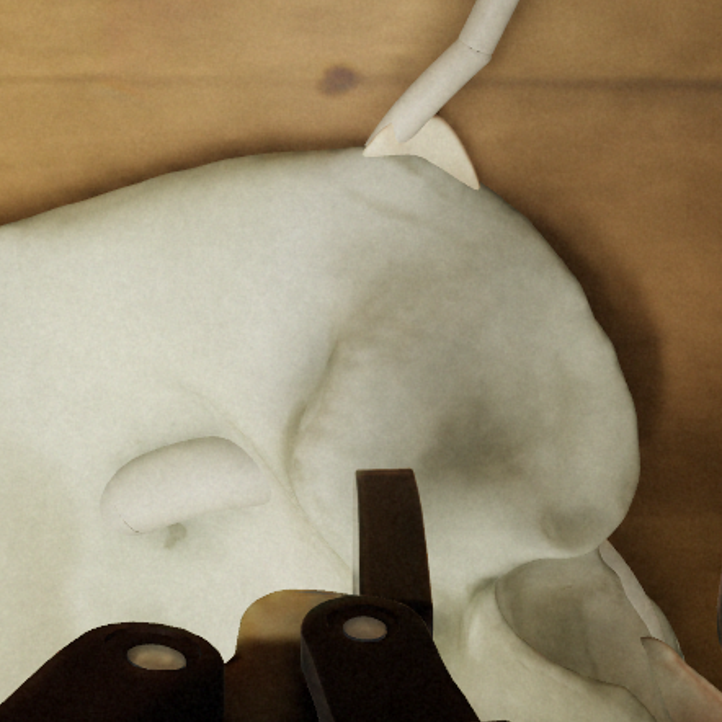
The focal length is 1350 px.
Estimate the camera's range to the point at (160, 366). Round it.
=> 22 centimeters
Estimate the camera's range to the point at (304, 178). Round it.
=> 20 centimeters
Estimate the camera's range to the point at (360, 151). Round it.
=> 21 centimeters
Estimate the camera's range to the point at (59, 283). Round it.
=> 22 centimeters
Estimate the camera's range to the point at (23, 102). Round it.
=> 22 centimeters
Estimate the camera's range to the point at (458, 89). Round it.
=> 20 centimeters
Let me know the depth of the point at (695, 334). Round it.
=> 22 centimeters
how far is it the point at (360, 151) to the point at (23, 102)
Round it.
=> 6 centimeters
